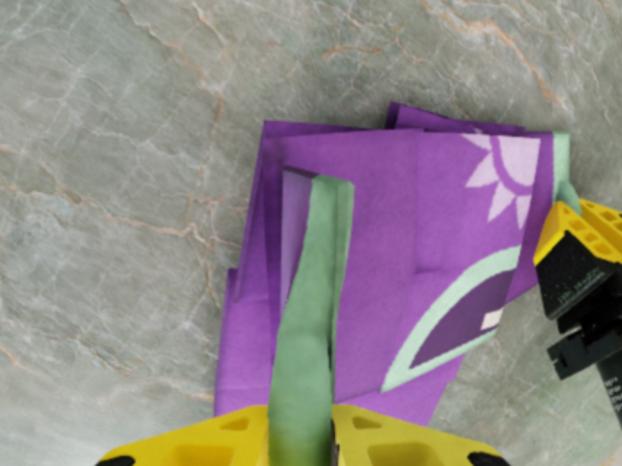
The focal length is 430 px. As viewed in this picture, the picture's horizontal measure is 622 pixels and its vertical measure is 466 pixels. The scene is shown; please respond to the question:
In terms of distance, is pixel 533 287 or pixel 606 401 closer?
pixel 533 287

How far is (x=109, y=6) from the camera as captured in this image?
0.498 ft

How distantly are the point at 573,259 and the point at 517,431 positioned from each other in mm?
235

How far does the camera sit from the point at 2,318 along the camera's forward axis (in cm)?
18.4

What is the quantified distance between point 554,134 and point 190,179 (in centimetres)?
21.1

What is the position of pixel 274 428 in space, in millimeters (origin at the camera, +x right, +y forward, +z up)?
(-6, 74, -36)

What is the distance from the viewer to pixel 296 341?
0.08 metres

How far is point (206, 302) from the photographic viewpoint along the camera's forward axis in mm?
214

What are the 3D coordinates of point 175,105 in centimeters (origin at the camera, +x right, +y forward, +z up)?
(-5.8, 17.6, 5.6)

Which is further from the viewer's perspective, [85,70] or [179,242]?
[179,242]

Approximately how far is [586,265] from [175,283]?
8.49 inches

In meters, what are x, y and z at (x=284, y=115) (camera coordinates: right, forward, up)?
(-0.012, 0.191, 0.054)

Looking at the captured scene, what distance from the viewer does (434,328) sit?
0.732 ft

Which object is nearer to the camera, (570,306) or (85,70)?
(85,70)

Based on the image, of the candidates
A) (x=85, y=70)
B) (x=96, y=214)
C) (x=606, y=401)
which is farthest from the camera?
(x=606, y=401)

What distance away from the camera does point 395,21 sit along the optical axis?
18.8 centimetres

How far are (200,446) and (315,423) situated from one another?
0.84 inches

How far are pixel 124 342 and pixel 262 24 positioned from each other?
0.570 feet

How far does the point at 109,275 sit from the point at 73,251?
2.2 centimetres

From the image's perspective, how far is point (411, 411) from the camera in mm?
267

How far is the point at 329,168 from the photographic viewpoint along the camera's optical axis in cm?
15.3

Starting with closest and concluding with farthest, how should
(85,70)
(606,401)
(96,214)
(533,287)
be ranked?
1. (85,70)
2. (96,214)
3. (533,287)
4. (606,401)

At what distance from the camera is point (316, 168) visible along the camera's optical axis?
15.0 cm
